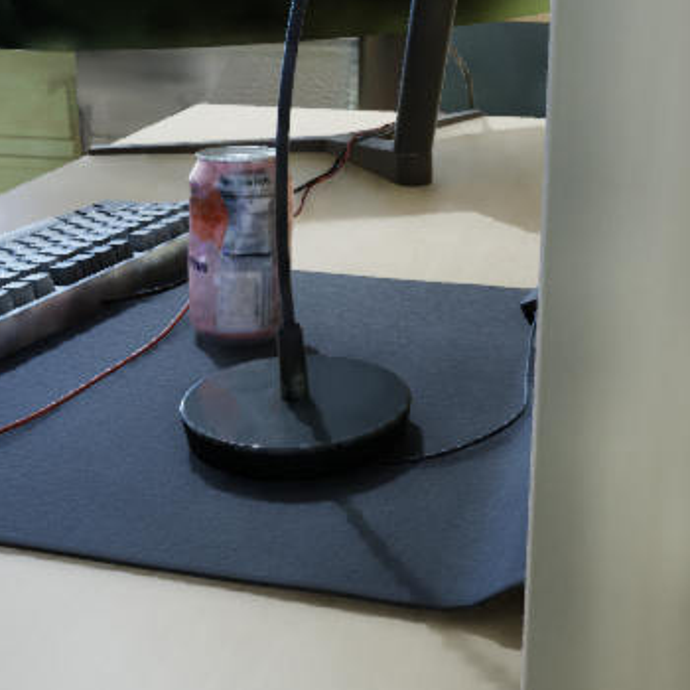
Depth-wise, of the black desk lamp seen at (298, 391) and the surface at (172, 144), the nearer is the black desk lamp seen at (298, 391).
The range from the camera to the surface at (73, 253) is 81.7cm.
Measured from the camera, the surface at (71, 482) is 58.0cm away.
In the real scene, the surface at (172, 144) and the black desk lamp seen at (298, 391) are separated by 73.4cm, point to point.
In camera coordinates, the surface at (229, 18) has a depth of 124.2cm.
